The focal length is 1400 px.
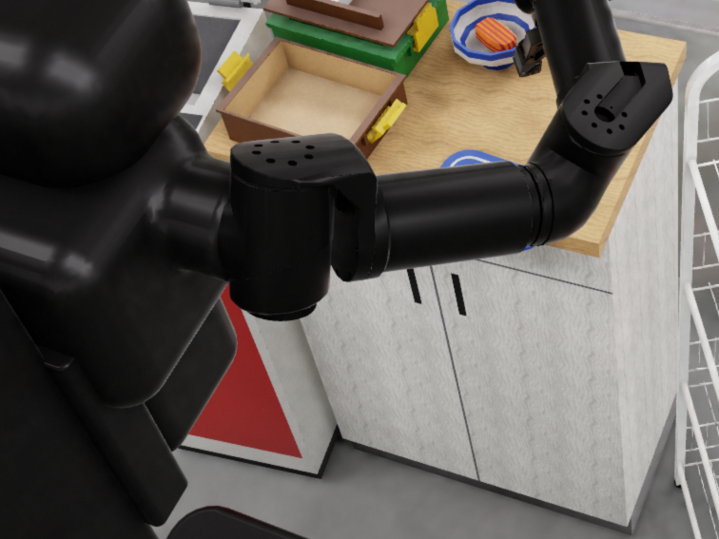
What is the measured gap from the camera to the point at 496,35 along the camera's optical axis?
1.847m

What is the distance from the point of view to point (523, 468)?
2346mm

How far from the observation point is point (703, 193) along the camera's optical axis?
5.750 feet

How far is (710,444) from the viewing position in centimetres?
249.8

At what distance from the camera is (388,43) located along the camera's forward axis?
5.949 ft

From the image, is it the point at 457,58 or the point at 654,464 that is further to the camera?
the point at 654,464

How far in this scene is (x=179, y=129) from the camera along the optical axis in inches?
47.46

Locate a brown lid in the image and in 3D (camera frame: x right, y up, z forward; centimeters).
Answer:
(356,3), at (-0.5, 35.8, 187.2)

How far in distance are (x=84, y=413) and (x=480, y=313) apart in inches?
34.75

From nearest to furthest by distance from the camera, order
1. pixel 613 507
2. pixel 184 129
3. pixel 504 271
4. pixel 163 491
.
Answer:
pixel 184 129
pixel 163 491
pixel 504 271
pixel 613 507

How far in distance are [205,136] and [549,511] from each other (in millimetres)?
988

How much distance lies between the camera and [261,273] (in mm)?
1153

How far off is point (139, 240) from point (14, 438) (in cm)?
19.8

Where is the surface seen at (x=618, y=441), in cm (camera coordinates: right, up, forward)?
(39.8, -26.4, 214.0)

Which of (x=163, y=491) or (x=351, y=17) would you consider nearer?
(x=163, y=491)

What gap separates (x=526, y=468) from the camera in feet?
7.684

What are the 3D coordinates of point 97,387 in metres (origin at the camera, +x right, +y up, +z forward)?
(-0.228, -0.103, 1.230)

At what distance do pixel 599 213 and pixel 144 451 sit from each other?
65.5 cm
